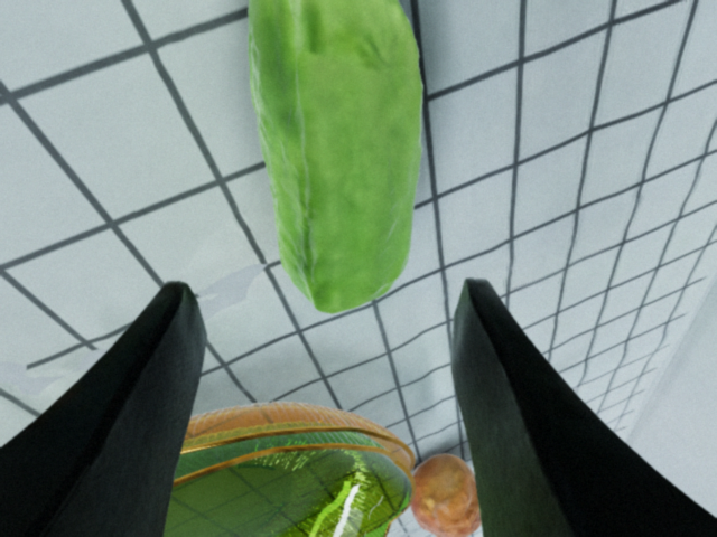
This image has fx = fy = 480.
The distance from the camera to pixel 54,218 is 154 mm.
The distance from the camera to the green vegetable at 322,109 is 117 mm.
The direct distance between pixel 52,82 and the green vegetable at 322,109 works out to 76 mm.
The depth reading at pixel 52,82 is 129 mm.
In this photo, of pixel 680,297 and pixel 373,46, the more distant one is pixel 680,297.
